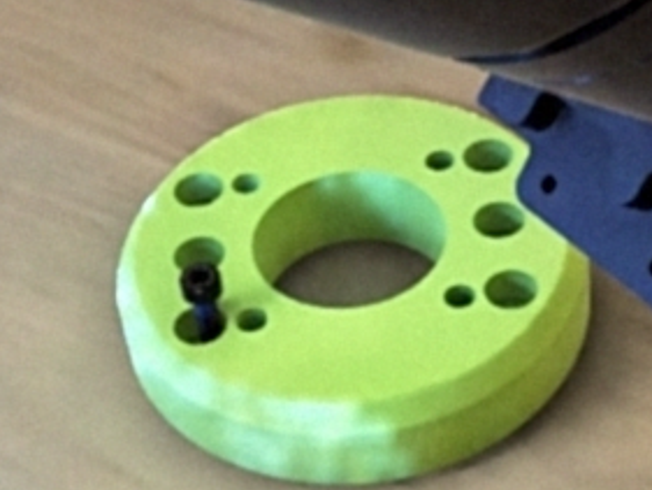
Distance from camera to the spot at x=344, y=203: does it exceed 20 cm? Yes
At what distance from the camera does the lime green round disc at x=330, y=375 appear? 37.7 cm
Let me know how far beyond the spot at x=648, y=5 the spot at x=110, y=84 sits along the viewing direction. 29.3 cm
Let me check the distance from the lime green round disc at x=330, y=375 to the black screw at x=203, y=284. 2.9 cm
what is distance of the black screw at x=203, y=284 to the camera 38.3 cm
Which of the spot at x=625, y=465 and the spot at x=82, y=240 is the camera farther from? The spot at x=82, y=240
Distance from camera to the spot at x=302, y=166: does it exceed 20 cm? Yes
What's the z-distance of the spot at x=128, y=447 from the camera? 39.6 cm
